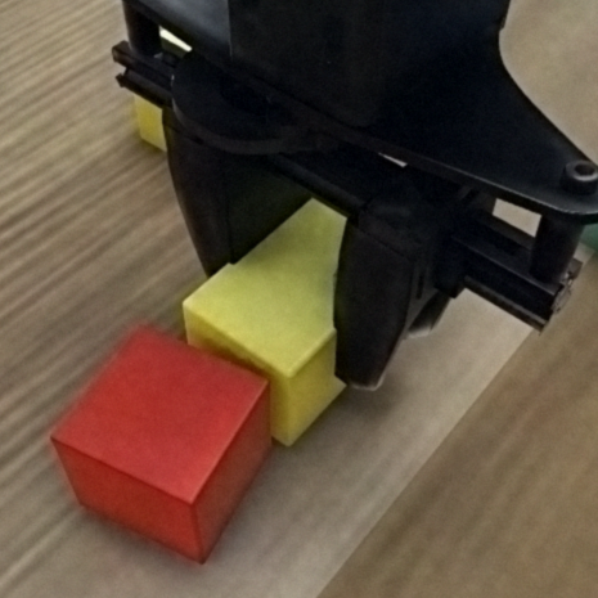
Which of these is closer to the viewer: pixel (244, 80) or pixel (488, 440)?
pixel (244, 80)
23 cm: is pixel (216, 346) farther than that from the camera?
no
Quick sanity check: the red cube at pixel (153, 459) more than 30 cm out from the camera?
no
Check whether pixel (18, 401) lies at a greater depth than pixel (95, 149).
no
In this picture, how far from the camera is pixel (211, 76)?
15.2 cm
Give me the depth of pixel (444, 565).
16.4 cm
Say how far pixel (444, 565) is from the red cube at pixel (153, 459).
6.2 cm
